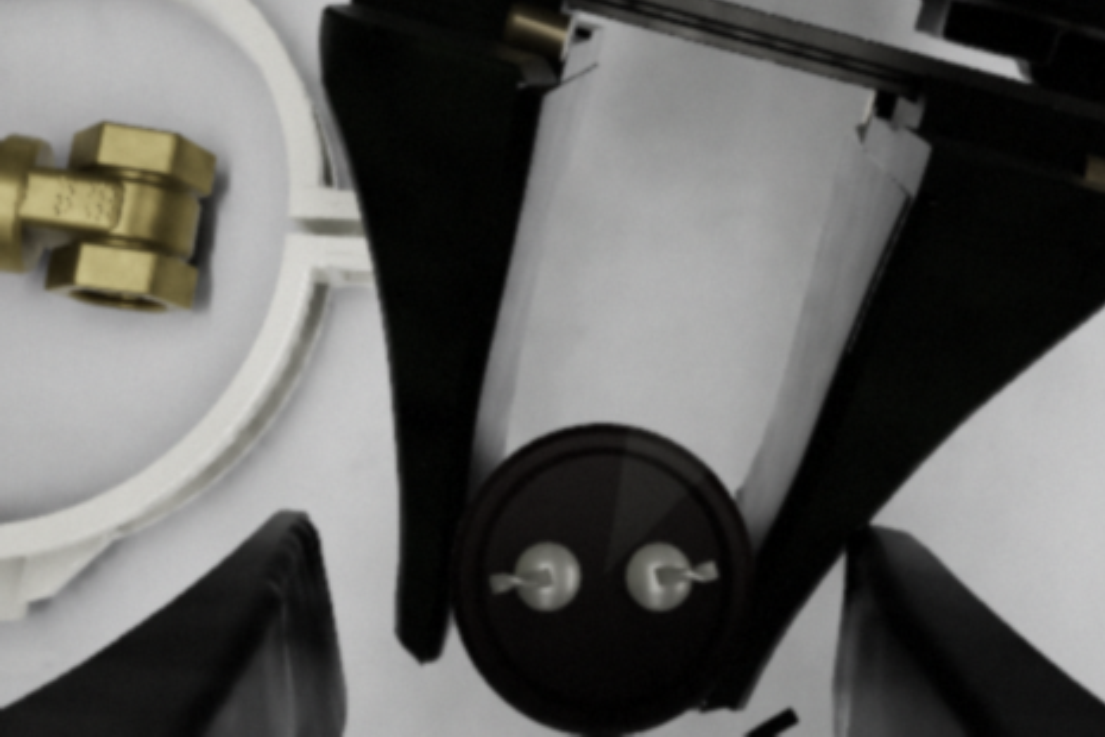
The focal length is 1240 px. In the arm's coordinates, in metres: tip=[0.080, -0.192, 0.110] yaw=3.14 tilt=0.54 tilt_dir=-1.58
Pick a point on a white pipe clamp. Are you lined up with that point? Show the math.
White pipe clamp: pixel (41, 564)
Where the gripper would land: (590, 593)
Gap right in the image ≈ -0.097 m
Gap up in the image ≈ -0.002 m
Image right, in the arm's axes = (cos(yaw), sin(yaw)) = (cos(3.14), sin(3.14)) = (-1.000, 0.002)
Image up, in the arm's axes = (-sin(yaw), cos(yaw)) = (-0.002, -1.000)
Move = gap right × image right + gap up × image up = -0.097 × (-1.000, 0.002) + (-0.002) × (-0.002, -1.000) = (0.097, 0.002) m
Goal = tip + move = (0.080, -0.192) + (0.097, 0.002) = (0.177, -0.190) m
Length of the move = √(0.097² + 0.002²) = 0.097 m
Lined up (within 0.02 m)? 0.097 ≥ 0.02, so no
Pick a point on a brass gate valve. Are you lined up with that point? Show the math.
Brass gate valve: pixel (131, 200)
Where the gripper would land: (590, 593)
Gap right in the image ≈ -0.086 m
Gap up in the image ≈ 0.063 m
Image right, in the arm's axes = (cos(yaw), sin(yaw)) = (cos(3.14), sin(3.14)) = (-1.000, 0.002)
Image up, in the arm's axes = (-sin(yaw), cos(yaw)) = (-0.002, -1.000)
Move = gap right × image right + gap up × image up = -0.086 × (-1.000, 0.002) + 0.063 × (-0.002, -1.000) = (0.086, -0.063) m
Goal = tip + move = (0.080, -0.192) + (0.086, -0.063) = (0.166, -0.255) m
Length of the move = √(0.086² + (-0.063)²) = 0.107 m
Lined up (within 0.02 m)? 0.107 ≥ 0.02, so no
